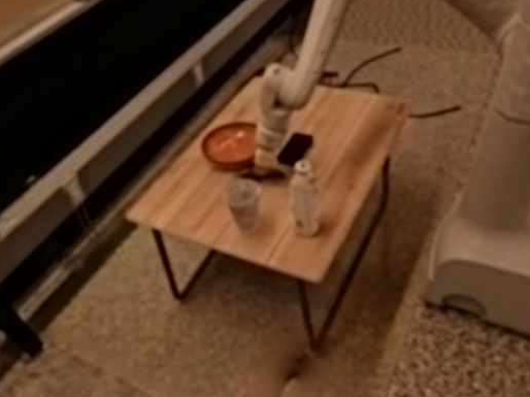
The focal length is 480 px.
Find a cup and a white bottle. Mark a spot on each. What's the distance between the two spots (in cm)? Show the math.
Cup: pixel (243, 207), depth ≈ 118.4 cm
White bottle: pixel (307, 212), depth ≈ 116.0 cm
Offset in the image plane ≈ 15.4 cm
Depth offset = 118.4 − 116.0 = 2.4 cm
Total distance = √(offset in the image plane² + depth offset²) = √(15.4² + 2.4²) = 15.6 cm
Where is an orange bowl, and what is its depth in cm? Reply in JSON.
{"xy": [218, 142], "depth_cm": 155.2}
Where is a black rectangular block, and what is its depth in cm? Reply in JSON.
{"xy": [293, 146], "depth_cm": 145.3}
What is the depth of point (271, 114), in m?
1.194
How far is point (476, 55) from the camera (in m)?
2.510
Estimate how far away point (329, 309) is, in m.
1.598
